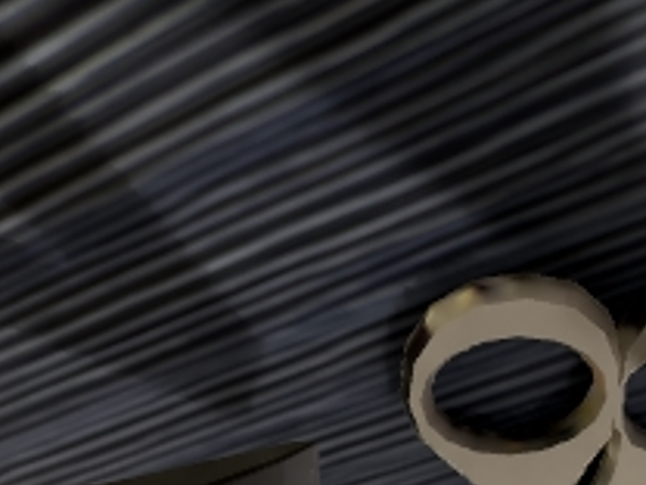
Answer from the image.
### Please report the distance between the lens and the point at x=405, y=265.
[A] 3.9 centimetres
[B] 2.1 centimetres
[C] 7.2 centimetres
C

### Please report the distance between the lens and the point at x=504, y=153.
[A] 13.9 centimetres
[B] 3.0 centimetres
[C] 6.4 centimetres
C

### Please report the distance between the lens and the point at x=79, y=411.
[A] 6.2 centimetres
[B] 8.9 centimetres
B

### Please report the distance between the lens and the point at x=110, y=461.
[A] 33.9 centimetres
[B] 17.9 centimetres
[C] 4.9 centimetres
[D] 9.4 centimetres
D

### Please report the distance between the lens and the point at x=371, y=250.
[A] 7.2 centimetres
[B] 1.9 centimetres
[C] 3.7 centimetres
A

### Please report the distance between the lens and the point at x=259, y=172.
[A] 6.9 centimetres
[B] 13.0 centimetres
A

